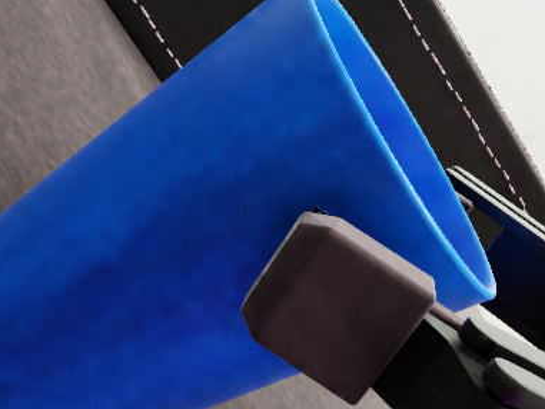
> Find the distance between the spot at pixel column 195, row 383 and the camera. Use cm.
approximately 15.8 centimetres
> Distance of the spot at pixel column 388, row 179 from the lens? Use cm.
approximately 13.6 centimetres
> Who is nearer to the camera, the spot at pixel column 368, row 315 or the spot at pixel column 241, row 70?
the spot at pixel column 368, row 315
